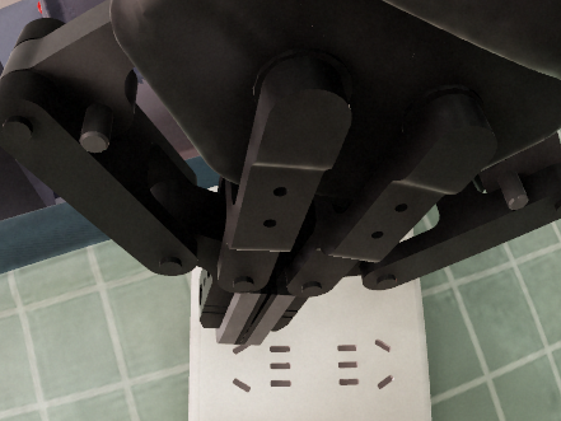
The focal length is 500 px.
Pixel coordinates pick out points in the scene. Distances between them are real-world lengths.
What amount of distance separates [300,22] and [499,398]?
20.6 cm

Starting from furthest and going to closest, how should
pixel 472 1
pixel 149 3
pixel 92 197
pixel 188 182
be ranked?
1. pixel 188 182
2. pixel 92 197
3. pixel 149 3
4. pixel 472 1

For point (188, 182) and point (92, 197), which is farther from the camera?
point (188, 182)

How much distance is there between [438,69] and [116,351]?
177 mm

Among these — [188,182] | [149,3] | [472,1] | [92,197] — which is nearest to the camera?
[472,1]

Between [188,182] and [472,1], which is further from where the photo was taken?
[188,182]

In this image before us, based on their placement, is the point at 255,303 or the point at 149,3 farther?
the point at 255,303

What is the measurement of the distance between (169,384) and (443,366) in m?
0.121

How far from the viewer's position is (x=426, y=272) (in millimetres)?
123

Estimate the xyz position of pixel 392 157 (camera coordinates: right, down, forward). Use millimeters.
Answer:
(19, -9, 86)

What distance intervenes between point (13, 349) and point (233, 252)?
146 mm

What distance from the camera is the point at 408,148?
8.2 centimetres

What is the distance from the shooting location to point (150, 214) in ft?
0.308

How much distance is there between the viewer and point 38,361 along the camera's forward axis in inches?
7.59

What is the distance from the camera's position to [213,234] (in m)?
0.112

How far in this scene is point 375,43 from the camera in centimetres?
7.0

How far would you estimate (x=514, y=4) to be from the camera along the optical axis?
3.7 centimetres

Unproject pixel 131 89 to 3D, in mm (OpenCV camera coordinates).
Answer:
(-25, -21, 84)

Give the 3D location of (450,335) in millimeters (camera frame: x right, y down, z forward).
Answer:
(80, 56, 219)

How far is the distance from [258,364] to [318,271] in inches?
2.83

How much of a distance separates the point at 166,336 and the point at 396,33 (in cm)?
17.1

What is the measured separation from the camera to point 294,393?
0.171m

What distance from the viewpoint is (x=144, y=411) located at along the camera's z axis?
0.190 metres
